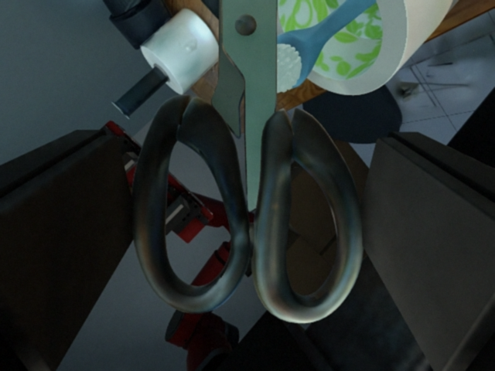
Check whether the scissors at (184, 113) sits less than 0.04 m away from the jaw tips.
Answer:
Yes
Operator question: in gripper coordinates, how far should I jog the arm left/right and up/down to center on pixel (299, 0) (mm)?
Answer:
Right 38 mm, up 60 mm
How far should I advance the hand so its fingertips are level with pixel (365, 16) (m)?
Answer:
0.19 m
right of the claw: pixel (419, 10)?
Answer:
Yes
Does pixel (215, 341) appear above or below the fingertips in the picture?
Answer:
Below
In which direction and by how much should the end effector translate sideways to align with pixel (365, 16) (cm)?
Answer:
Right 10 cm
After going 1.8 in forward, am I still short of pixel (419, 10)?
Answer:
Yes
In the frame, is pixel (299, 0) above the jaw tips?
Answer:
Yes
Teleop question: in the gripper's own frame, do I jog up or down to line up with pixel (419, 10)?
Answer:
Up
